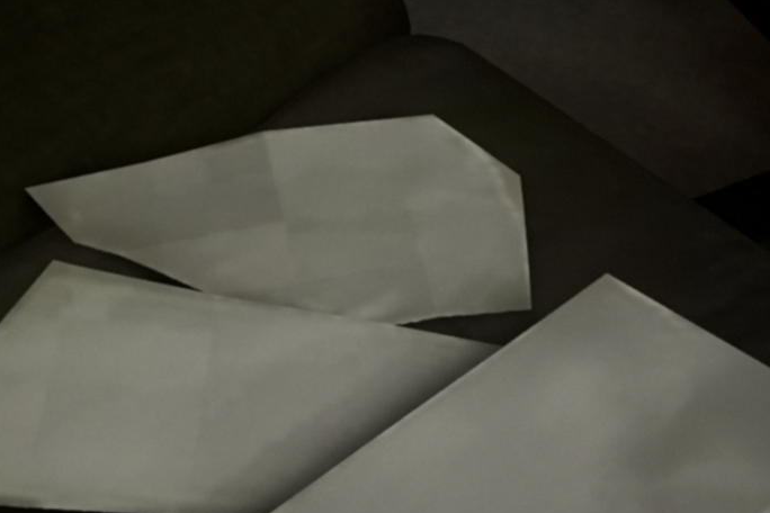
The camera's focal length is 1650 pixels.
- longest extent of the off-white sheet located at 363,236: 8.8 inches
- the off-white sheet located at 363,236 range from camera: 34.1 inches
